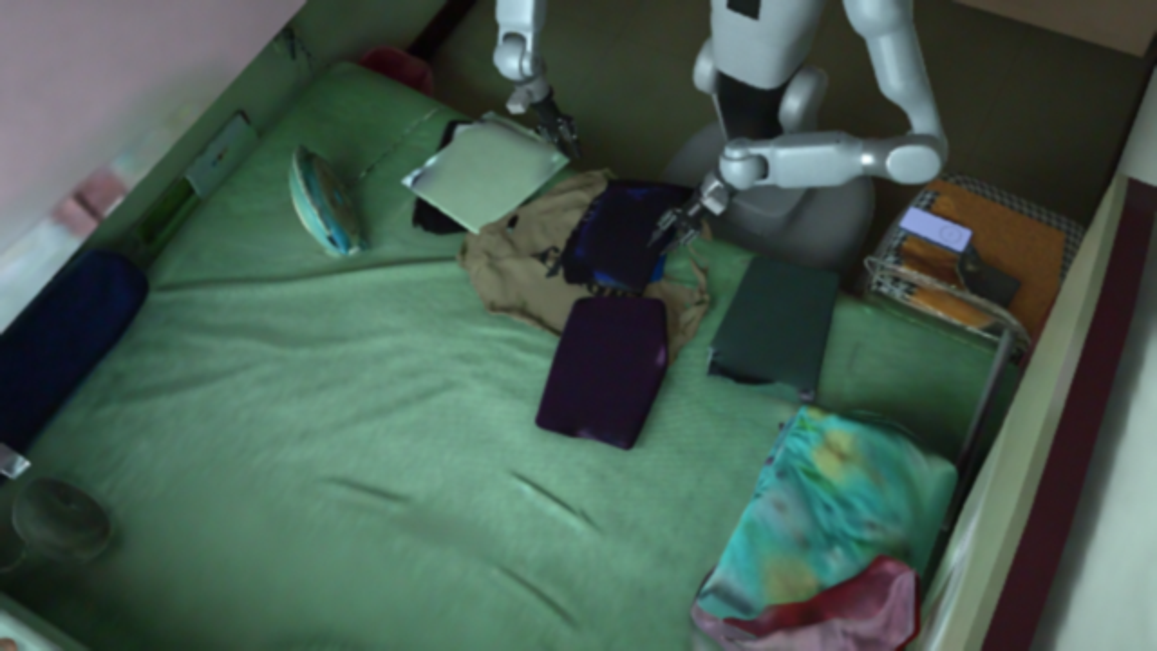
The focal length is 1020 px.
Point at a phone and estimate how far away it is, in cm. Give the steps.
Position in the image: (924, 230)
Edge pixels: (904, 216), (968, 243)
Span in pixels = √((968 - 904)² + (243 - 216)²) = 69 px
Actual span ≈ 15.9 cm
Distance from the camera = focal length × actual span / span in pixels = 1020 × 15.9 / 69 = 235.0 cm
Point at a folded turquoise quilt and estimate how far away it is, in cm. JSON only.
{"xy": [814, 492], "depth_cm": 196.0}
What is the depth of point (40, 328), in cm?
230.2
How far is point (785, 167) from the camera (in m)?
2.064
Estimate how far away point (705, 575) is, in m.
2.017
